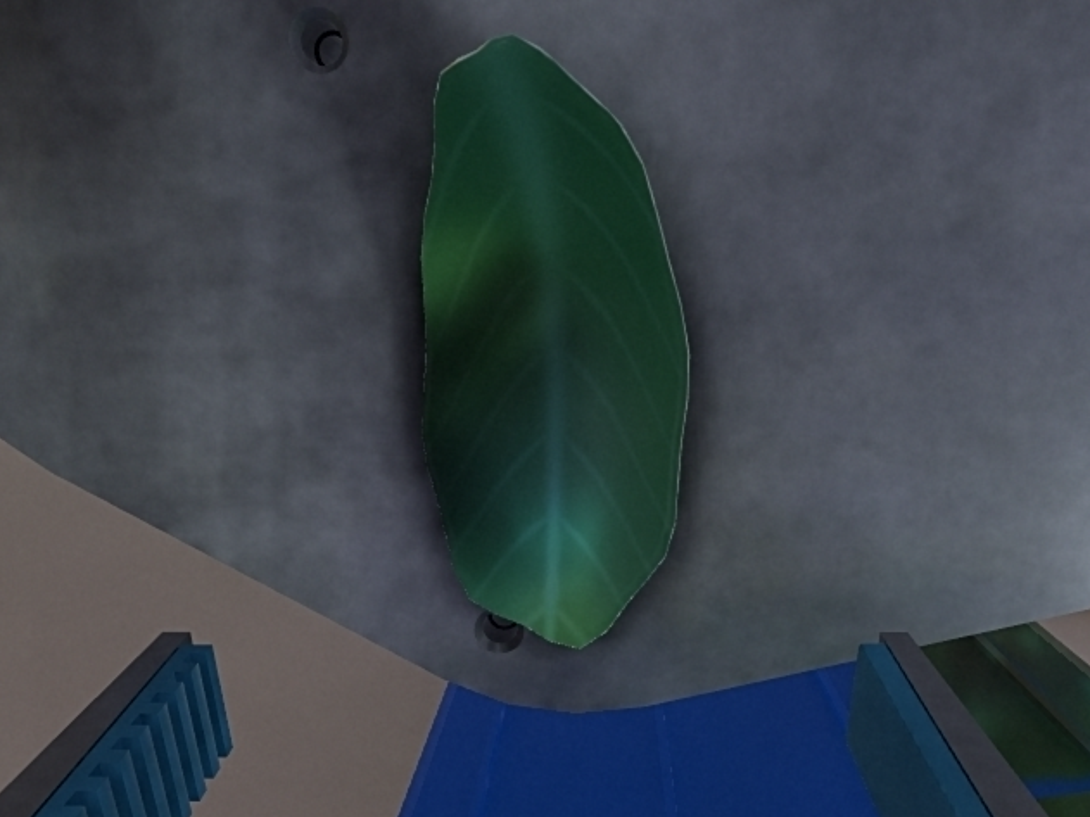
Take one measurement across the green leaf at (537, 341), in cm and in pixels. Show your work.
Physical size ≈ 5.6 cm
Edge pixels: (426, 341), (687, 341)
Apparent size = 687 - 426 = 261 px
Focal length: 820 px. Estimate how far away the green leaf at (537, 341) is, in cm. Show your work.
Depth = focal length * physical size / apparent size = 820 * 5.6 / 261 = 17.6 cm
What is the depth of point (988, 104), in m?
0.173
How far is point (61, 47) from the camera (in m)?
0.174
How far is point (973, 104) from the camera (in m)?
0.173
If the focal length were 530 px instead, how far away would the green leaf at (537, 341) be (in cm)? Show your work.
Depth = focal length * physical size / apparent size = 530 * 5.6 / 261 = 11.4 cm
